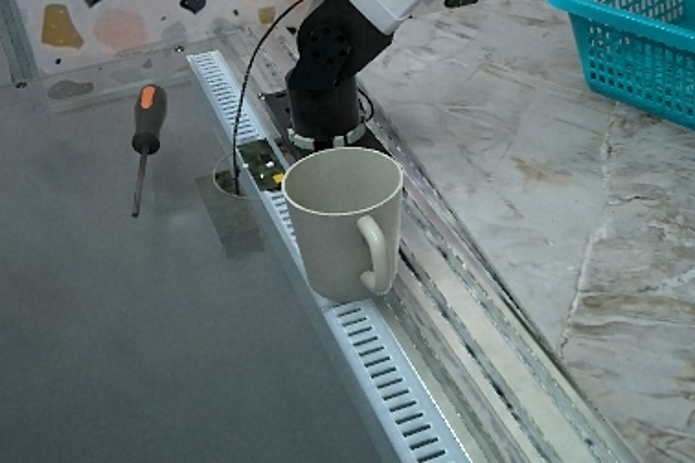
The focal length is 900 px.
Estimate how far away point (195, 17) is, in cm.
105.4
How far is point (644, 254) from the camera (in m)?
0.685
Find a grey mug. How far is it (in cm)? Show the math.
Pixel: (353, 252)
Opposite edges: (341, 146), (341, 300)
Apparent span = 300 - 146 = 154 px
Real span ≈ 11.4 cm
Depth = focal length * real span / apparent span = 900 * 11.4 / 154 = 66.6 cm
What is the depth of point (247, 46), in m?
1.036
